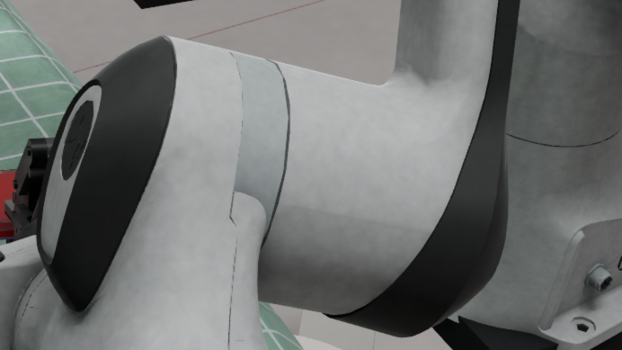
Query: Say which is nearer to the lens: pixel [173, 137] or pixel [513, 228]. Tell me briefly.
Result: Of pixel [173, 137] and pixel [513, 228], the lower depth value goes to pixel [173, 137].
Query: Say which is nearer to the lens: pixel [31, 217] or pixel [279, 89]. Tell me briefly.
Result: Of pixel [31, 217] and pixel [279, 89], the lower depth value goes to pixel [279, 89].
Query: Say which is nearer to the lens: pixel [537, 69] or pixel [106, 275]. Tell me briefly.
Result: Of pixel [537, 69] and pixel [106, 275], the lower depth value goes to pixel [106, 275].
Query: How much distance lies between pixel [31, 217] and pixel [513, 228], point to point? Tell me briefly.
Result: The estimated distance from pixel [513, 228] to pixel [31, 217] is 344 mm.
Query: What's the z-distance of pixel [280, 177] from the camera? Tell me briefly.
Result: The range from the camera to pixel [280, 177] is 664 mm.
